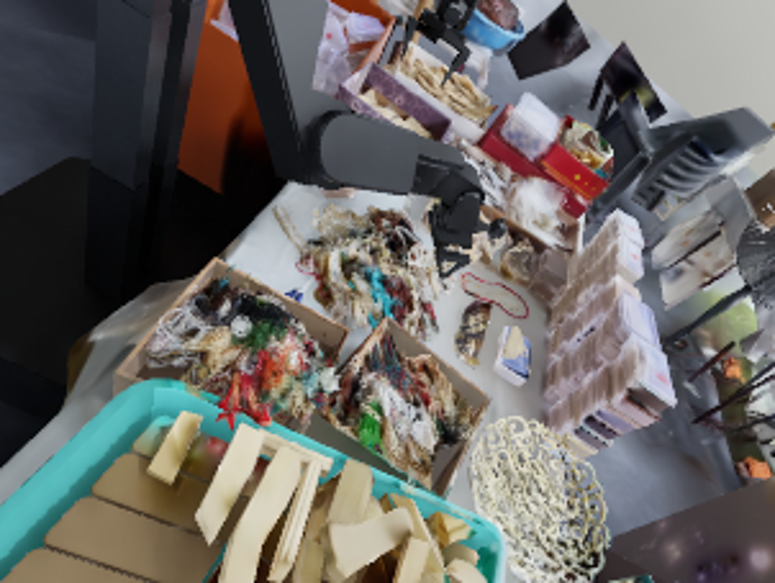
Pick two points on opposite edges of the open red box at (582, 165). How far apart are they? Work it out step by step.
True size ≈ 19.2 cm
Endpoints: (555, 138), (605, 188)
Size in the image = √((605 − 555)² + (188 − 138)²) = 71 px
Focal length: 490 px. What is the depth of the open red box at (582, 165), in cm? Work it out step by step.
Depth = focal length × true size / size in the image = 490 × 19.2 / 71 = 132.5 cm
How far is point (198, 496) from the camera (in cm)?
51.9
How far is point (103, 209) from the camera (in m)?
0.95
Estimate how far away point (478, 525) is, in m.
0.66
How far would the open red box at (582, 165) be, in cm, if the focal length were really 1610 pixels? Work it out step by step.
Depth = focal length × true size / size in the image = 1610 × 19.2 / 71 = 435.4 cm
